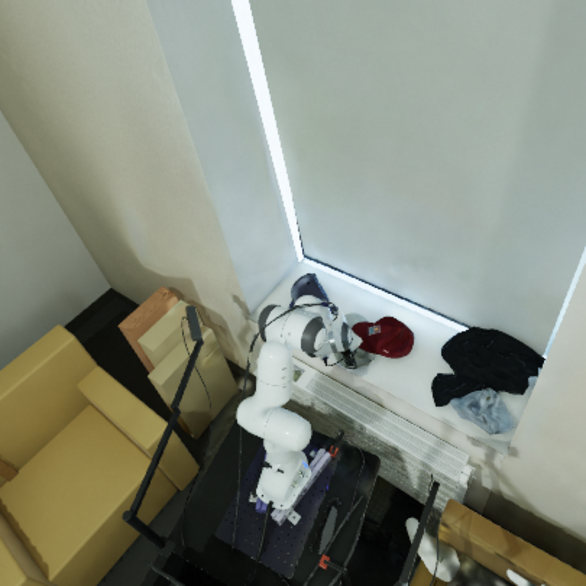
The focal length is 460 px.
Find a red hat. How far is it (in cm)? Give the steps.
Position in the image: (401, 343)
Edges: (378, 354), (387, 315)
Size in the image = sqrt((387 - 378)^2 + (354 - 315)^2) = 40 px
Real size: about 18.3 cm
Depth = focal length * real size / size in the image = 460 * 18.3 / 40 = 210.4 cm
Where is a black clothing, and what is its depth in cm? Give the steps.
Position in the image: (494, 369)
Edges: (481, 328), (490, 387)
Size in the image = sqrt((490 - 481)^2 + (387 - 328)^2) = 60 px
Real size: about 24.3 cm
Depth = focal length * real size / size in the image = 460 * 24.3 / 60 = 186.3 cm
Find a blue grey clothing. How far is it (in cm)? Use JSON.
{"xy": [466, 407], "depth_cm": 167.0}
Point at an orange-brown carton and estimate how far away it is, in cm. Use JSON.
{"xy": [130, 323], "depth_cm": 246.4}
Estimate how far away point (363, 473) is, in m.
1.69
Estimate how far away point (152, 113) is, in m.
1.65
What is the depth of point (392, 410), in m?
1.98
